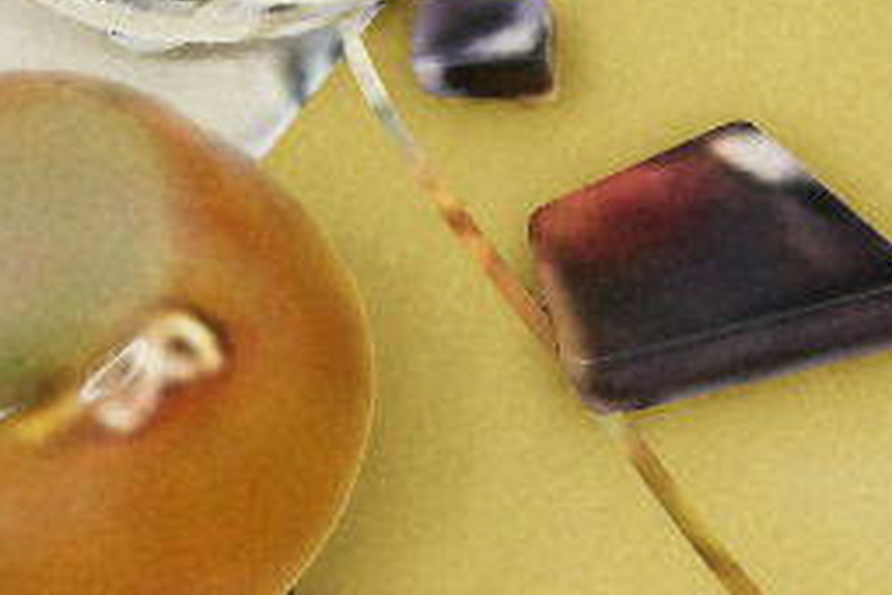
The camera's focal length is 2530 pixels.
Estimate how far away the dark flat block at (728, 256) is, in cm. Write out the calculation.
Real size ≈ 6.2 cm
Edge pixels: (545, 302), (867, 222)
Size in pixels = √((867 − 545)² + (302 − 222)²) = 332 px
Depth = focal length × real size ÷ size in pixels = 2530 × 6.2 ÷ 332 = 47.2 cm
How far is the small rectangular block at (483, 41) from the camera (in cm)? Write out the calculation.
Real size ≈ 3.0 cm
Edge pixels: (412, 38), (555, 46)
Size in pixels = √((555 − 412)² + (46 − 38)²) = 143 px
Depth = focal length × real size ÷ size in pixels = 2530 × 3.0 ÷ 143 = 53.1 cm
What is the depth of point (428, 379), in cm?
49.2
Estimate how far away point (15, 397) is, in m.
0.41
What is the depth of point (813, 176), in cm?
47.9
